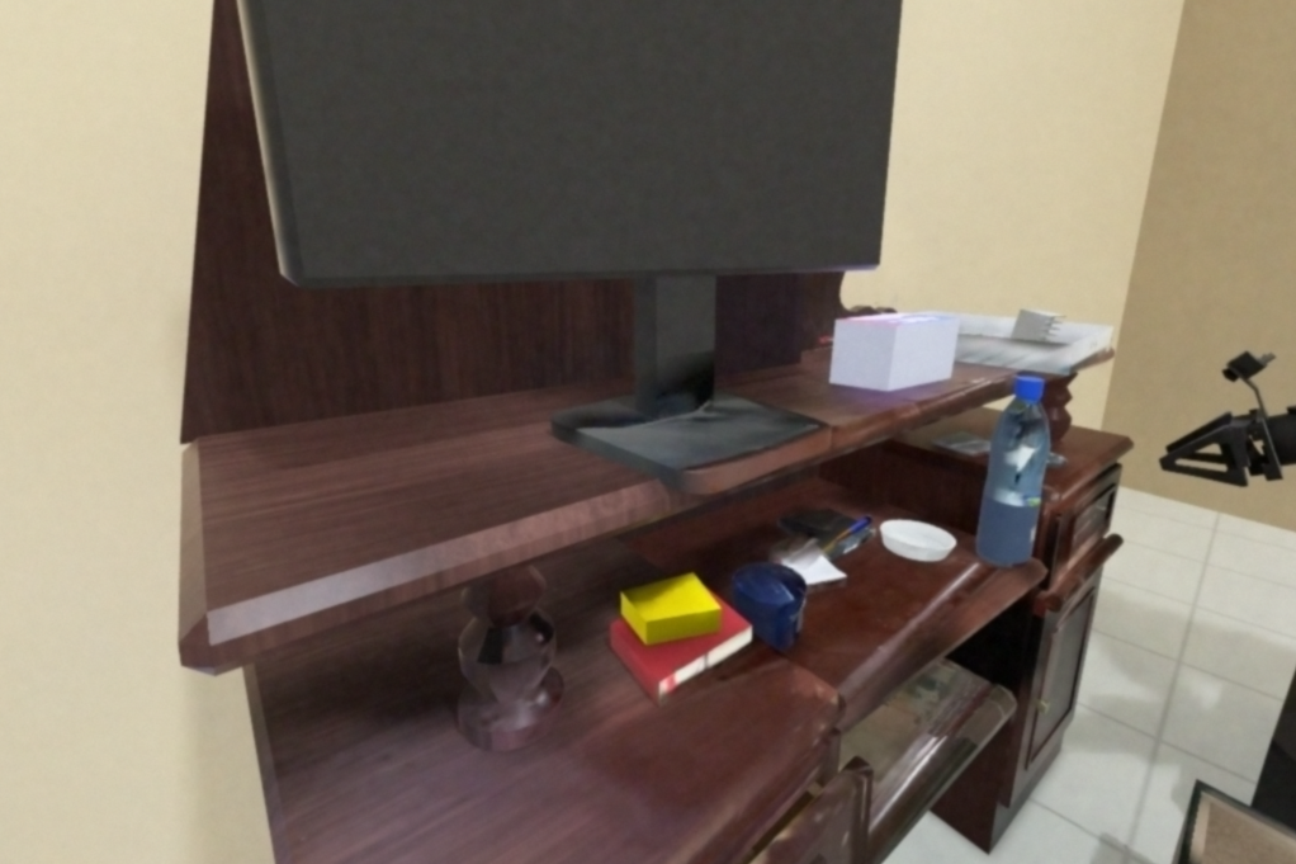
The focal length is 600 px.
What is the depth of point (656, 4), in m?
0.400
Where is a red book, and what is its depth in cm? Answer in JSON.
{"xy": [685, 667], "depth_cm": 42.5}
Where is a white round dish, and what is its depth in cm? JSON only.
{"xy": [898, 536], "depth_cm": 83.3}
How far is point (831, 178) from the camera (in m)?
0.548
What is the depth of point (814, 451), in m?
0.453
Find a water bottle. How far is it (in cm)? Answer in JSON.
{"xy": [1020, 458], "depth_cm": 72.6}
